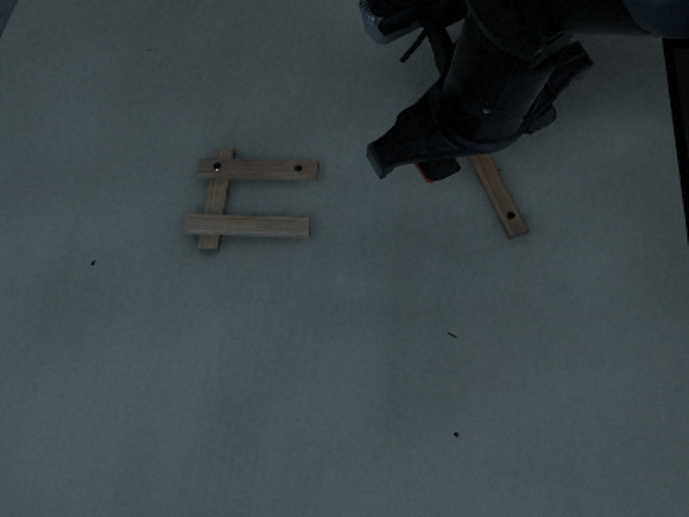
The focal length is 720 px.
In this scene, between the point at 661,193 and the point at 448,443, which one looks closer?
the point at 448,443

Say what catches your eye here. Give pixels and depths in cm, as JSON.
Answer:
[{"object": "plain pale wooden stick", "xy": [287, 227], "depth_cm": 62.6}, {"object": "brown wooden stick", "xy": [483, 173], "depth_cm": 63.1}]

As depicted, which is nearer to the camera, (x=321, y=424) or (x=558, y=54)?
(x=558, y=54)

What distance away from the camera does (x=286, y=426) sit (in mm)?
544

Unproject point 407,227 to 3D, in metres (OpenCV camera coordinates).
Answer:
(0.055, -0.027, 0.621)

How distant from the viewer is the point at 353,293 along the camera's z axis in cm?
59.5

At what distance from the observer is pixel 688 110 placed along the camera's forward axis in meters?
1.577

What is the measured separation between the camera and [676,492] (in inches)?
19.12

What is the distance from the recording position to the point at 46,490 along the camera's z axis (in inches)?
21.33

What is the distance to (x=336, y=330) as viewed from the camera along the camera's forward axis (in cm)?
58.0

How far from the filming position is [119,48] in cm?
78.1

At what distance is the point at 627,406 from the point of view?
1.705ft

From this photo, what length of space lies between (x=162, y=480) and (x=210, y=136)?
32.8 centimetres

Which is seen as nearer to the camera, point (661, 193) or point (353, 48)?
point (661, 193)

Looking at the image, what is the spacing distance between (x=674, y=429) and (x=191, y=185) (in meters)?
0.453

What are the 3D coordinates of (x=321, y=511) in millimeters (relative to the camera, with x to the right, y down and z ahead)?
(-16, 179, 509)

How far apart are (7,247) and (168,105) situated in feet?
0.669

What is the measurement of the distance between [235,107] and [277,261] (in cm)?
18.6
